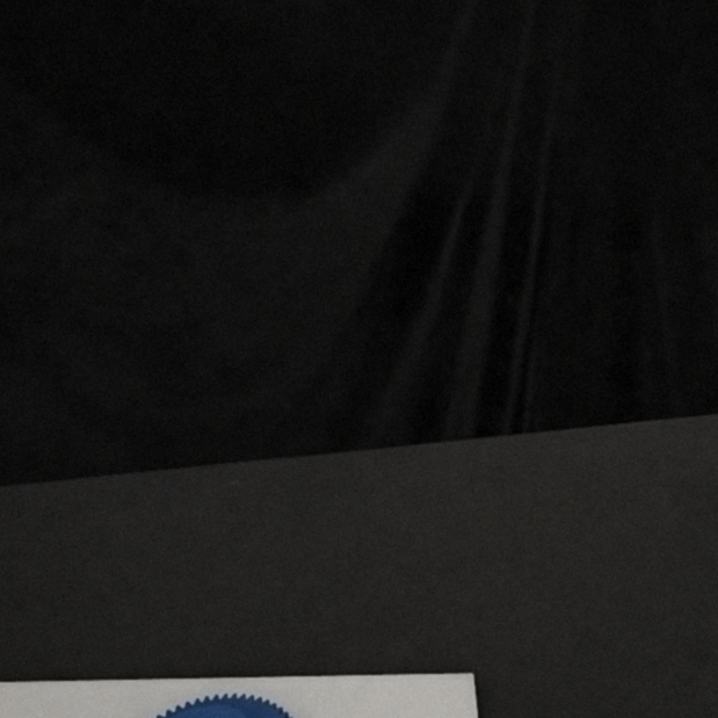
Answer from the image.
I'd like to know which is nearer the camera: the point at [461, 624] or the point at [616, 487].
point at [461, 624]

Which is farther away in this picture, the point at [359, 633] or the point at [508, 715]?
point at [359, 633]

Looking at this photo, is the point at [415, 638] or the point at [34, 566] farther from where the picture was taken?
point at [34, 566]

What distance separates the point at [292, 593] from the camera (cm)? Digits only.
29

